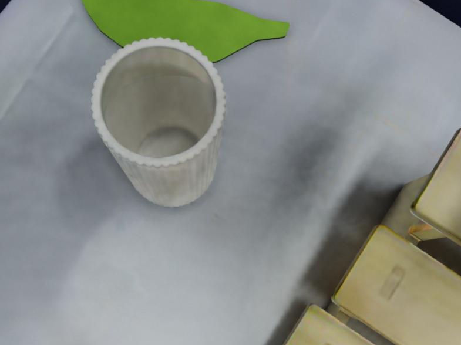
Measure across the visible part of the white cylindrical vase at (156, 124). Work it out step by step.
Physical size ~ 7.4 cm
Endpoints: (112, 155), (221, 80)
Apparent size = sqrt((221 - 112)**2 + (155 - 80)**2) = 132 px
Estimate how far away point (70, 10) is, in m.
0.547
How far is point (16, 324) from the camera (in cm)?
49.6
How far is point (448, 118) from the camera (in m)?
0.553
